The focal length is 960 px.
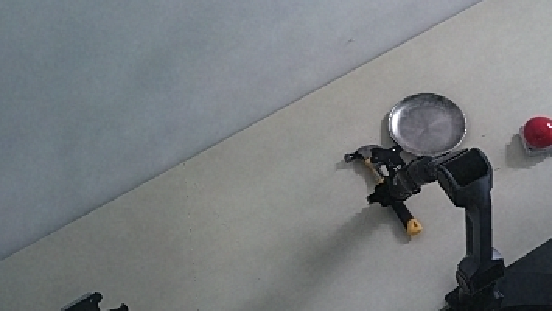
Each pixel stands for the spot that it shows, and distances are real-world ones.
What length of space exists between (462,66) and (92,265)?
1.094 metres

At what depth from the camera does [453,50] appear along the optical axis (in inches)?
102.25

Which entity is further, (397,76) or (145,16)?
(397,76)

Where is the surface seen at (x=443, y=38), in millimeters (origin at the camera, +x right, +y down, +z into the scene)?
(466, -326, 2625)

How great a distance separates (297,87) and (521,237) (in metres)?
0.694

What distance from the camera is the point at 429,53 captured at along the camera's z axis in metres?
2.598

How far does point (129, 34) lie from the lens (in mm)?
2038

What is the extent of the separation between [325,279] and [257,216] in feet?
0.790

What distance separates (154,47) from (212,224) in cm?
48.5

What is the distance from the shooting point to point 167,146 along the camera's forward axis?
7.817 feet

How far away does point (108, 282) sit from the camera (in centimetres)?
228.8

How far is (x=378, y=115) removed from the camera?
2494 mm

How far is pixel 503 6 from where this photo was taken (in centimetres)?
267.2

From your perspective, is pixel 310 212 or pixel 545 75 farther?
pixel 545 75

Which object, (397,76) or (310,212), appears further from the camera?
(397,76)

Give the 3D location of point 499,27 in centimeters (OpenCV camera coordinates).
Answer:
(62.5, -35.8, 263.1)

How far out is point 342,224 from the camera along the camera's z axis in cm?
231.9
